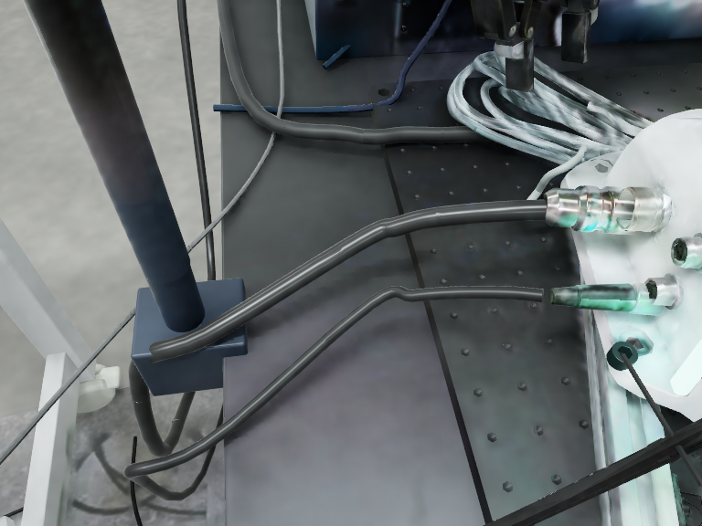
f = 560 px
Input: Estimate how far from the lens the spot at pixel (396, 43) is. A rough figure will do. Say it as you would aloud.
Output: Fifty-two centimetres.
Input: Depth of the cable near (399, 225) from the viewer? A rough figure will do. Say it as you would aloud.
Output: Thirty-two centimetres.
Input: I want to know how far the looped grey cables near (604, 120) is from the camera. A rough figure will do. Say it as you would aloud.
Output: Forty-two centimetres.
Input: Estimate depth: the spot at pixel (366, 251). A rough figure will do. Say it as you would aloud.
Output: Thirty-nine centimetres.
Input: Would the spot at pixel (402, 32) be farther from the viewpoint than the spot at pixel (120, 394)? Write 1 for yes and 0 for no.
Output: 0
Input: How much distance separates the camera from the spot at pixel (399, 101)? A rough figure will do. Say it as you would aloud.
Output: Forty-seven centimetres.
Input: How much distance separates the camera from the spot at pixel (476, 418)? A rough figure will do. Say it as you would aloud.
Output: Thirty centimetres.
